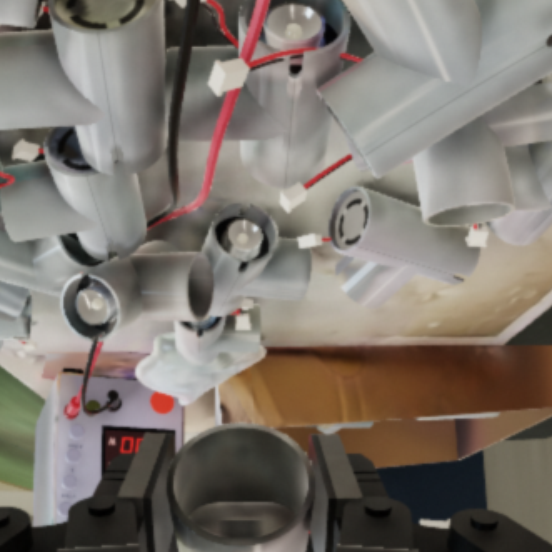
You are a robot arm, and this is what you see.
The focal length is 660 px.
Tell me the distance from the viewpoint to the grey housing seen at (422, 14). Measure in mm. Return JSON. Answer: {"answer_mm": 160}
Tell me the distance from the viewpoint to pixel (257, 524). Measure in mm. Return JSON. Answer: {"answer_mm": 153}
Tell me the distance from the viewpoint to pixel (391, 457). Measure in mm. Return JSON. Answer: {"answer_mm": 775}
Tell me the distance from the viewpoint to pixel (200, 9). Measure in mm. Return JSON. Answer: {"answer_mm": 202}
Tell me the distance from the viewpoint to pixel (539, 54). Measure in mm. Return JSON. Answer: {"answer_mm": 171}
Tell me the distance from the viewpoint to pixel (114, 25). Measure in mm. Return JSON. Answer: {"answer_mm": 171}
